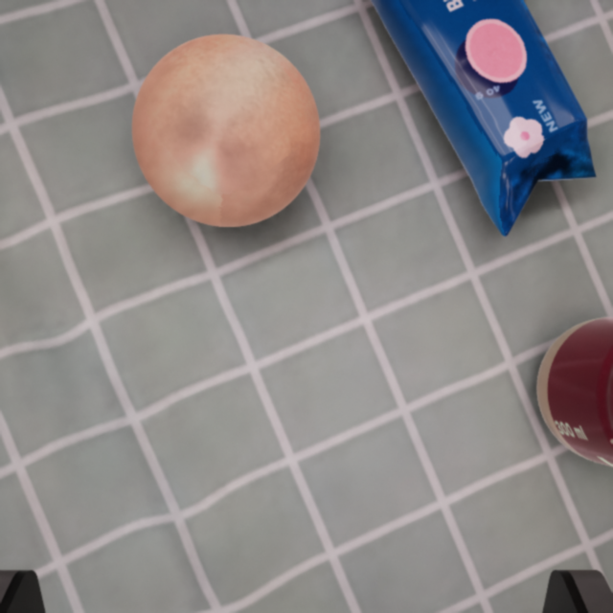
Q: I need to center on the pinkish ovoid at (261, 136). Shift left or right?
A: Left.
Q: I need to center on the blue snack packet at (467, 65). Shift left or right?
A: Right.
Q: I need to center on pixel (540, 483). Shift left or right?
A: Right.
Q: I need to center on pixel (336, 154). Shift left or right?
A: Right.
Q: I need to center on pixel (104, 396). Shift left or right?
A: Left.
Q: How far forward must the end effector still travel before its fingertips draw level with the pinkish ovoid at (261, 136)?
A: 0.119 metres.
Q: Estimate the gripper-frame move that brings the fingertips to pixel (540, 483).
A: Right 0.094 metres, down 0.084 metres, forward 0.126 metres.
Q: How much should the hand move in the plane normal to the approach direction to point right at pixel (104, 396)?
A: Left 0.070 metres, down 0.040 metres.
